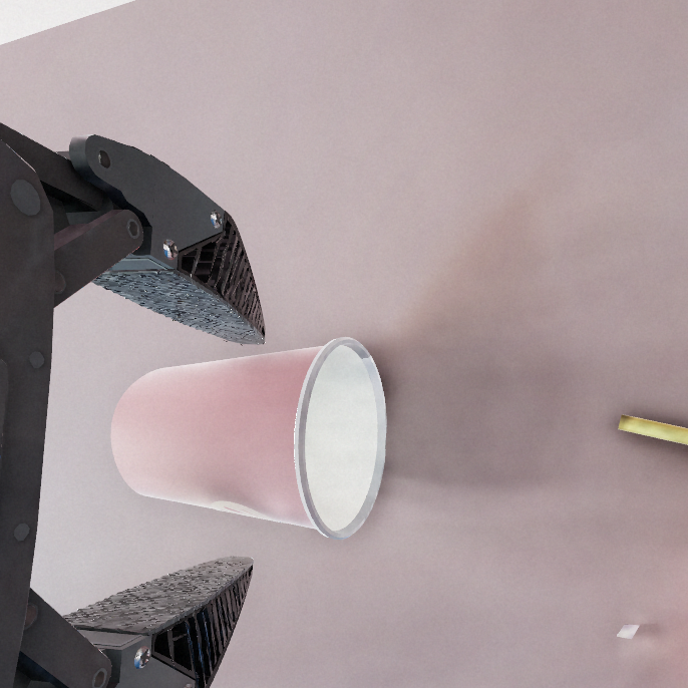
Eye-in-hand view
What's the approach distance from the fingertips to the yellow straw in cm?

The forward distance from the fingertips along the approach axis to the yellow straw is 1.5 centimetres.

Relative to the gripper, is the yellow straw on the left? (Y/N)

N

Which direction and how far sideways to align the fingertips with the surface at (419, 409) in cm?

In the left-right direction, the surface at (419, 409) is displaced from the claw by 5.8 centimetres right.

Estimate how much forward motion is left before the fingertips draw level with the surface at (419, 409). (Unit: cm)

Projected onto the approach axis, the distance from the fingertips to the surface at (419, 409) comes to 3.0 centimetres.

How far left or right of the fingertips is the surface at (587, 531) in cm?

The lateral shift required before the jaws line up with the surface at (587, 531) is 12.5 centimetres right.

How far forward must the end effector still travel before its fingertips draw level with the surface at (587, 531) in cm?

Moving straight along its axis, the tool tip reaches the level of the surface at (587, 531) after 2.6 centimetres.

